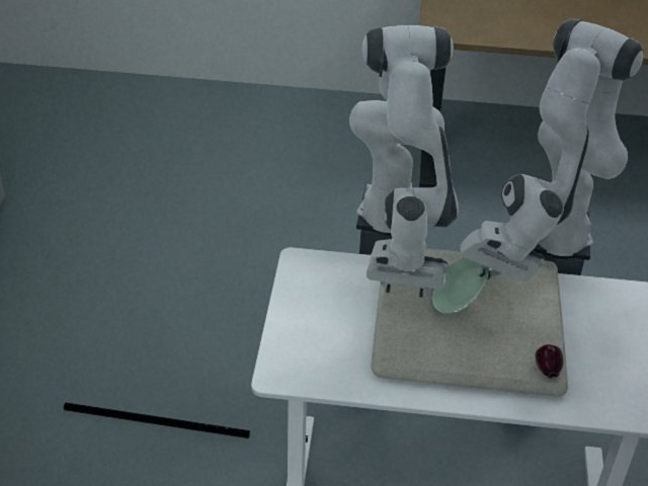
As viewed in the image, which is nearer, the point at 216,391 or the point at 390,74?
the point at 390,74

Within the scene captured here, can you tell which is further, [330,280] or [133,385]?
[133,385]

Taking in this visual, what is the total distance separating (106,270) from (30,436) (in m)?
0.795

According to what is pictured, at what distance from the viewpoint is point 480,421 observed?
3.362 m

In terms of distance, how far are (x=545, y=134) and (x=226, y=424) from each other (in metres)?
1.396

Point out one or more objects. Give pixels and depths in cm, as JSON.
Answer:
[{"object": "red apple", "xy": [554, 365], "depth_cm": 244.8}]

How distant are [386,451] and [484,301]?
0.805 meters

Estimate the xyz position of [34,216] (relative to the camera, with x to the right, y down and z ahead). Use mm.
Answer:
(-1154, -107, 4090)

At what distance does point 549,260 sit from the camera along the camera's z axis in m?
2.911

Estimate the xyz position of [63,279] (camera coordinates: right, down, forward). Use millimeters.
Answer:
(-971, 138, 3816)

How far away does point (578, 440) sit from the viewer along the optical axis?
3313mm

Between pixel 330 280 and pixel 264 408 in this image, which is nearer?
pixel 330 280

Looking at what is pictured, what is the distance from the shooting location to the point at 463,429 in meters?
3.334

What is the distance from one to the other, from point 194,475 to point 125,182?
1530 millimetres

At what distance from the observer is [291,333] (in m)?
2.644

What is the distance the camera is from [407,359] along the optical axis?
8.256ft

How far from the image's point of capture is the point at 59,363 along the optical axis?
11.486 ft

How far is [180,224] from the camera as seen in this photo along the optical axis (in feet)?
13.381
